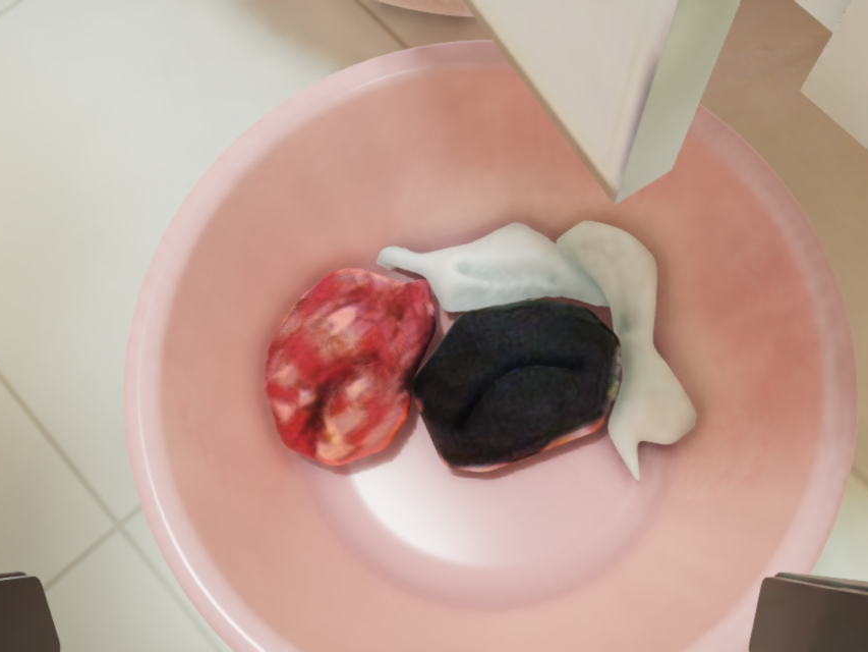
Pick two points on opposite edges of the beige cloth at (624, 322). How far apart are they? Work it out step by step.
Real size ≈ 11.8 cm
Opposite edges: (597, 222), (658, 443)
Size in the image = √((658 - 597)² + (443 - 222)²) = 229 px
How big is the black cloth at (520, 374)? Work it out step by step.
Real size ≈ 11.0 cm
Opposite edges: (419, 413), (618, 338)
Size in the image = √((618 - 419)² + (413 - 338)²) = 213 px
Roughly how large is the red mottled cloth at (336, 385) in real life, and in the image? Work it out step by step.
Real size ≈ 10.2 cm
Opposite edges: (313, 458), (374, 271)
Size in the image = √((374 - 313)² + (458 - 271)²) = 197 px
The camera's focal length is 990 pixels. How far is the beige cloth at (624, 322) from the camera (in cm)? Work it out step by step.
Depth = focal length · real size / size in the image = 990 · 11.8 / 229 = 51.0 cm
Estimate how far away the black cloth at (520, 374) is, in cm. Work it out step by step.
Depth = focal length · real size / size in the image = 990 · 11.0 / 213 = 51.1 cm
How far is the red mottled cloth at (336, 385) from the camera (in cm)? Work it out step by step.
Depth = focal length · real size / size in the image = 990 · 10.2 / 197 = 51.3 cm
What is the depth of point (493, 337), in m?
0.500
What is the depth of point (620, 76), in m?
0.194
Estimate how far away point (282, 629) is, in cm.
39.9
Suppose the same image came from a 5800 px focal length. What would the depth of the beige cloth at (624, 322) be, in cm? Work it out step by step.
Depth = focal length · real size / size in the image = 5800 · 11.8 / 229 = 298.9 cm
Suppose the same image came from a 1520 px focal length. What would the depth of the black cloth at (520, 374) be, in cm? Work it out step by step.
Depth = focal length · real size / size in the image = 1520 · 11.0 / 213 = 78.5 cm
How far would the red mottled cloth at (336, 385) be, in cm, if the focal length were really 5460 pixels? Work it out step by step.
Depth = focal length · real size / size in the image = 5460 · 10.2 / 197 = 282.7 cm
